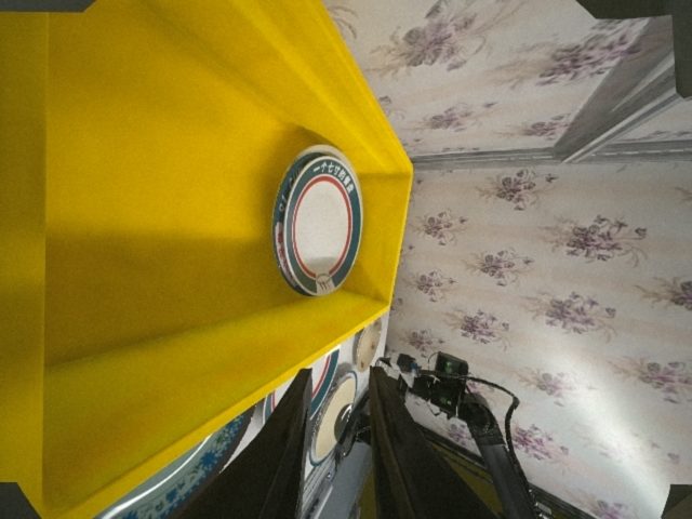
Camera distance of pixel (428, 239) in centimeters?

74.1 cm.

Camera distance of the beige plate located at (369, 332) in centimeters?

58.6 cm.

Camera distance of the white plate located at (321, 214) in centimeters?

28.3 cm.

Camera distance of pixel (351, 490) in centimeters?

72.2 cm.

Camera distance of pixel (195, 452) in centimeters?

20.2 cm.

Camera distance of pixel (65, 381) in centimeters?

11.4 cm.

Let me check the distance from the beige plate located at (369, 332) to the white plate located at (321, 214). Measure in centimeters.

41.5 cm.

